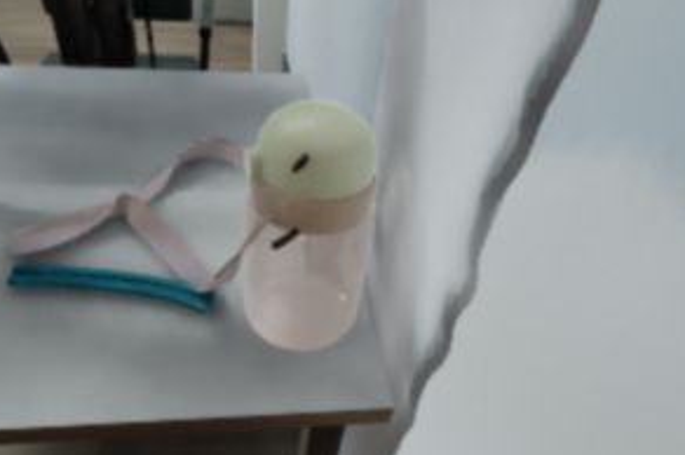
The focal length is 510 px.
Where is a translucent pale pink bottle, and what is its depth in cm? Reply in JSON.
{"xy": [306, 259], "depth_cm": 32.9}
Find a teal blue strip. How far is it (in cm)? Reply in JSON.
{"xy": [123, 284], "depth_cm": 42.6}
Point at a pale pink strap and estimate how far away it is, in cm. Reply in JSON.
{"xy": [184, 266], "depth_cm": 45.5}
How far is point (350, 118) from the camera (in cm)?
31.0
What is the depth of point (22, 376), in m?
0.368
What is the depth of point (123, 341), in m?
0.397
